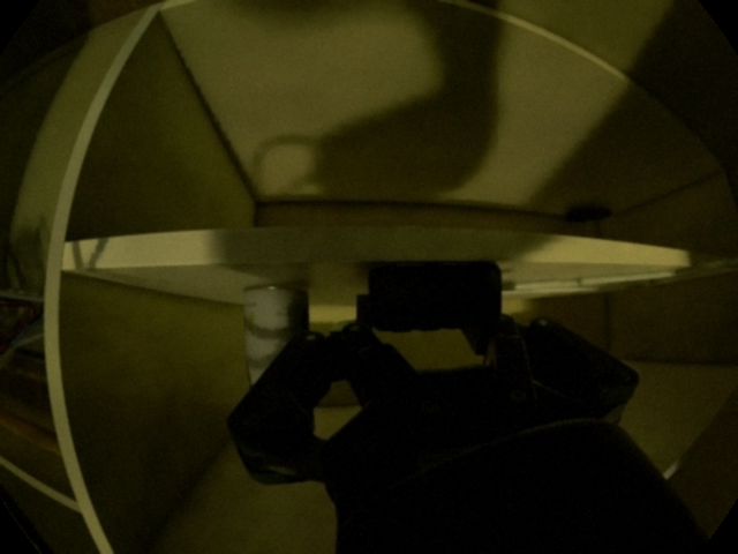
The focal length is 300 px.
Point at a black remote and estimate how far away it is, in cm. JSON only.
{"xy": [394, 286], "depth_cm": 10.8}
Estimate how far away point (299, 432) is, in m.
0.070
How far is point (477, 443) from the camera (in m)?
0.064
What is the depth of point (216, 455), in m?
0.246
